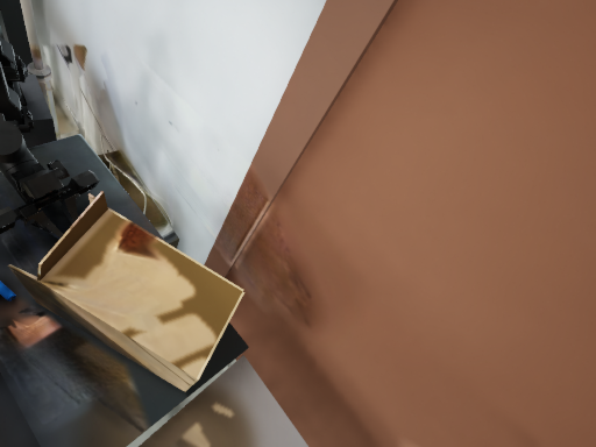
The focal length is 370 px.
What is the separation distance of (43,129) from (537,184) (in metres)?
0.976

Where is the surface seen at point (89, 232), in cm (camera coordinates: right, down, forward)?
(-33.8, 1.4, 59.1)

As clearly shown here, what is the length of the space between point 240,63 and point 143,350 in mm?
547

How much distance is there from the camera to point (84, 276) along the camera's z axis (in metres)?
0.559

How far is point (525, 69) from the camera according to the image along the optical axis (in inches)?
15.56

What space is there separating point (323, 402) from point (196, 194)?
2.341 feet

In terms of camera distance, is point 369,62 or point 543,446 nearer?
point 369,62

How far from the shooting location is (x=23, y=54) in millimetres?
1403

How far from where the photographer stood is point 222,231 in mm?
1033

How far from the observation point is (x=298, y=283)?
0.890 metres

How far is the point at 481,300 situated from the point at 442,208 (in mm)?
155

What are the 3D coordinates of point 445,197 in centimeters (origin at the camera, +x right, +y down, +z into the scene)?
(21.1, -3.8, 52.4)

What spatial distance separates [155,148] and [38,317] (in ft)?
2.163

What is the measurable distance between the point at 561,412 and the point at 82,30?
5.048ft

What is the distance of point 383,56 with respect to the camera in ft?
1.642

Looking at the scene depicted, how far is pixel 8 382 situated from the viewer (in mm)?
572

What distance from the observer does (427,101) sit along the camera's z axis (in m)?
0.484

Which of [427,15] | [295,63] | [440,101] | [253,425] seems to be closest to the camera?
[427,15]

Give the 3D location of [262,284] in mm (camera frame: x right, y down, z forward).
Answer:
(-99, 171, 1023)

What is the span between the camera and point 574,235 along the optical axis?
429mm

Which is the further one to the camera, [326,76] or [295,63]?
[295,63]

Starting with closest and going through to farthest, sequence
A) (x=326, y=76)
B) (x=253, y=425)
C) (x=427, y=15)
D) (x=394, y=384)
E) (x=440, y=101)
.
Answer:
1. (x=427, y=15)
2. (x=440, y=101)
3. (x=326, y=76)
4. (x=253, y=425)
5. (x=394, y=384)

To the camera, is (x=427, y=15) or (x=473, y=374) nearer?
(x=427, y=15)
